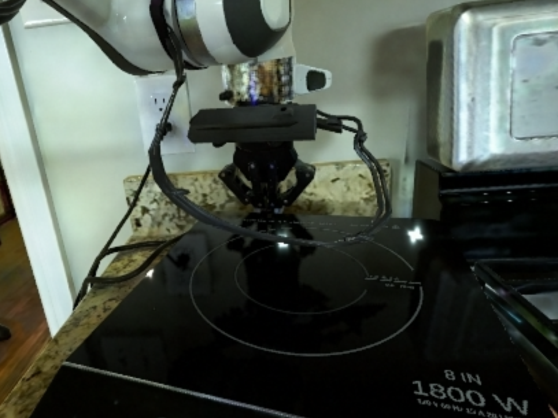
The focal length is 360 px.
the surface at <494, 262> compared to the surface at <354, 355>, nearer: The surface at <354, 355>.
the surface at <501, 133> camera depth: 15.8 inches.
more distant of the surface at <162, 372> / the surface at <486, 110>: The surface at <486, 110>.
